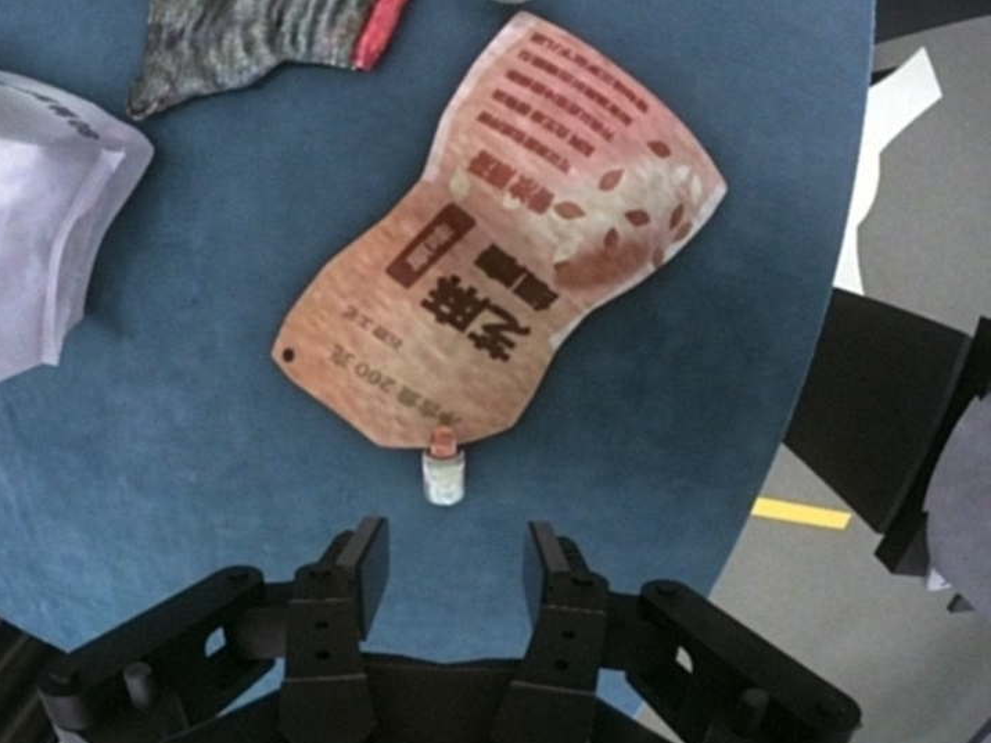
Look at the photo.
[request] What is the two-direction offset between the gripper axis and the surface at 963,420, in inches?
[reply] right: 11.5, then up: 1.0
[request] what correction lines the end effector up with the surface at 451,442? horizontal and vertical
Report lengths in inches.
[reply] left: 0.2, then up: 0.7
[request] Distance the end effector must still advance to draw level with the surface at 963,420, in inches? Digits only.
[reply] 2.5
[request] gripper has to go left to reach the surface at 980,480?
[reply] No
